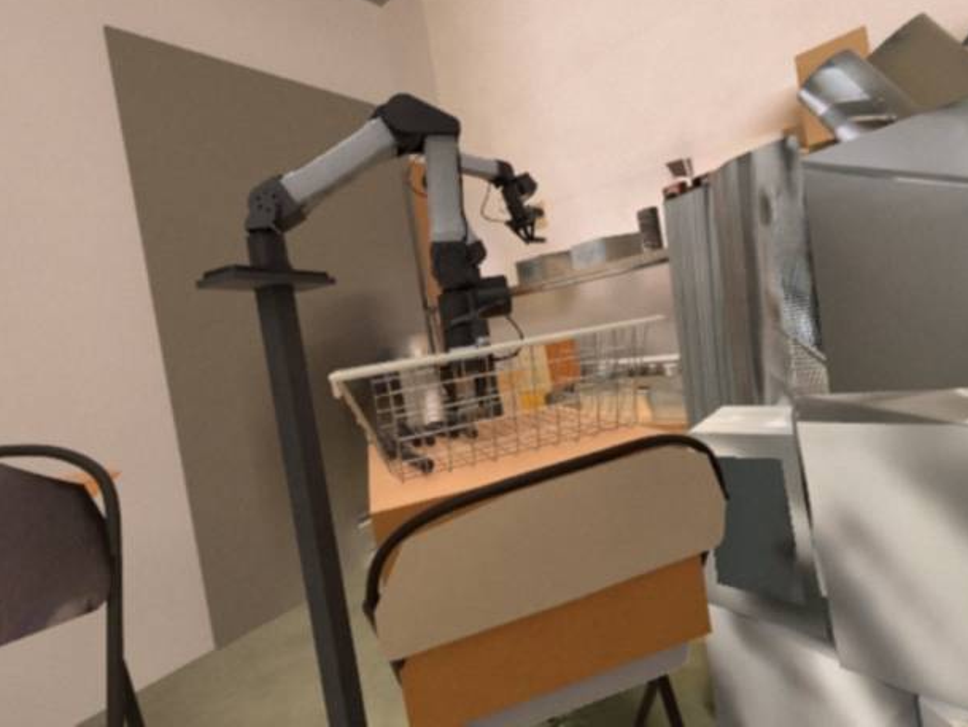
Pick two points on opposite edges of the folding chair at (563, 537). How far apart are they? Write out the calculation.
Actual size: about 44.1 cm
Edges: (365, 617), (723, 473)
Apparent size = sqrt((723 - 365)^2 + (617 - 473)^2) = 386 px
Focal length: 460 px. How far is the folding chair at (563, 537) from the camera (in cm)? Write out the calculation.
Distance = focal length * actual size / apparent size = 460 * 44.1 / 386 = 52.6 cm
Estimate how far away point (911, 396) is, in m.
0.619
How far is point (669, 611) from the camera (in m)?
0.616
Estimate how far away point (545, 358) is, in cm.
170.3
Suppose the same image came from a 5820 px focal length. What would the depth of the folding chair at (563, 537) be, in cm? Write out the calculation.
Distance = focal length * actual size / apparent size = 5820 * 44.1 / 386 = 664.9 cm
